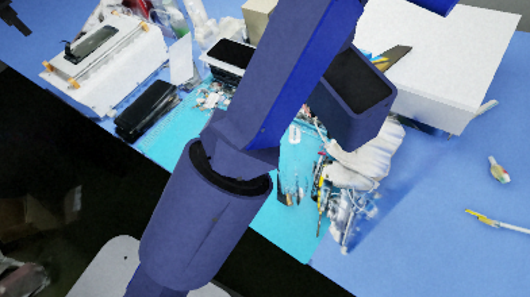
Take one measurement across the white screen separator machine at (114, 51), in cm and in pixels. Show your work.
Real size ≈ 24.2 cm
Endpoints: (67, 94), (147, 22)
Size in the image = √((147 − 67)² + (94 − 22)²) = 108 px
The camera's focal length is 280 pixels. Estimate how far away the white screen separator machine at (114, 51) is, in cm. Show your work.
Depth = focal length × real size / size in the image = 280 × 24.2 / 108 = 62.7 cm
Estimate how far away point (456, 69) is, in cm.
41.4
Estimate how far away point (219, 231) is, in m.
0.170
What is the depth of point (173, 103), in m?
0.641
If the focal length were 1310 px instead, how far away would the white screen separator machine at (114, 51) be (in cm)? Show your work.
Depth = focal length × real size / size in the image = 1310 × 24.2 / 108 = 293.5 cm
